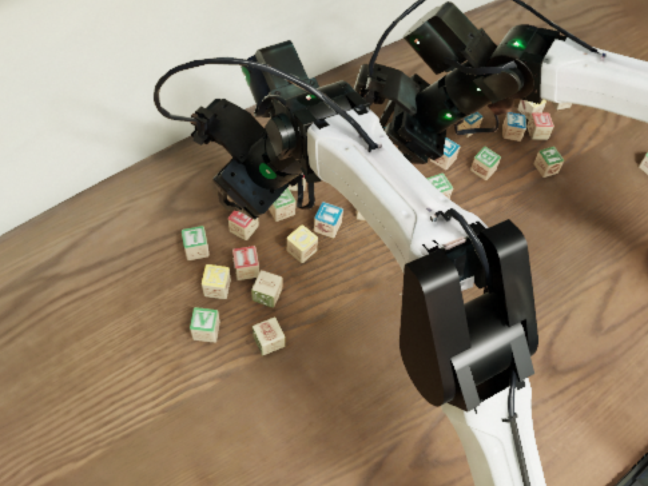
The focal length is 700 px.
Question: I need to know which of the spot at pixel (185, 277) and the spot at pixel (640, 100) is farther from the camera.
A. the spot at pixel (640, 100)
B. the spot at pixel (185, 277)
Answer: B

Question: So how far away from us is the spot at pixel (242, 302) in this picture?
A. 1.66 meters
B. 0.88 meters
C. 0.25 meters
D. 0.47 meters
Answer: B

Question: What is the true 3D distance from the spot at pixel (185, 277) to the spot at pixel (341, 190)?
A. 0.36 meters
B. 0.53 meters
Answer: A

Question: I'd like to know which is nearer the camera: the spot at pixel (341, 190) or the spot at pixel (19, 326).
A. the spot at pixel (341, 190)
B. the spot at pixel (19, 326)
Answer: A

